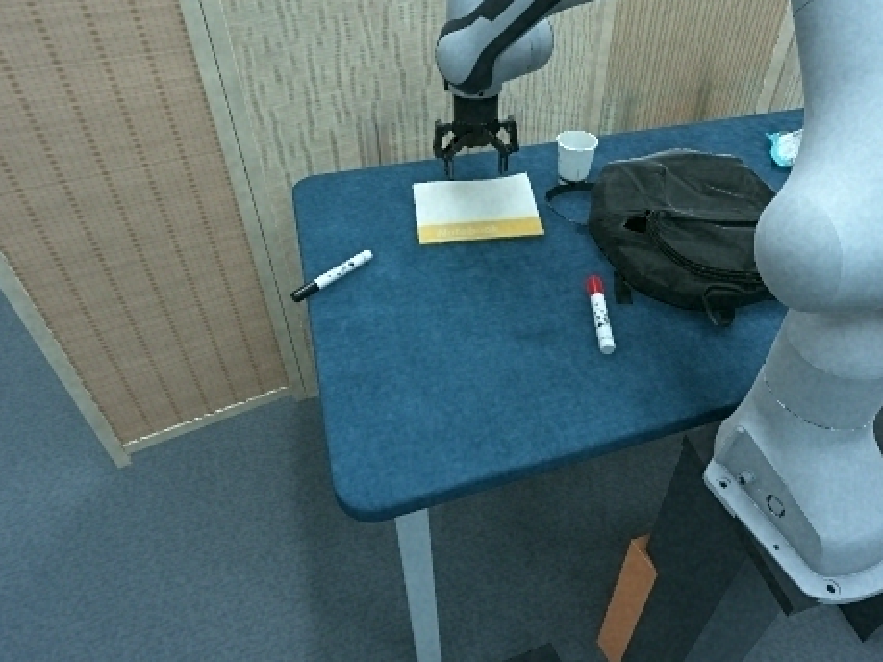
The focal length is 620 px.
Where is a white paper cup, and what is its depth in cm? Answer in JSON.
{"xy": [576, 168], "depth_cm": 113.9}
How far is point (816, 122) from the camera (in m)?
0.490
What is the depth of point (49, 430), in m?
1.541
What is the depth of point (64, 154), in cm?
103.6
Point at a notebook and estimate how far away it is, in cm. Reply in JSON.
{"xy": [453, 220], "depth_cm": 105.9}
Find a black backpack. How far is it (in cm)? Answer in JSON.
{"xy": [689, 203], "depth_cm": 104.9}
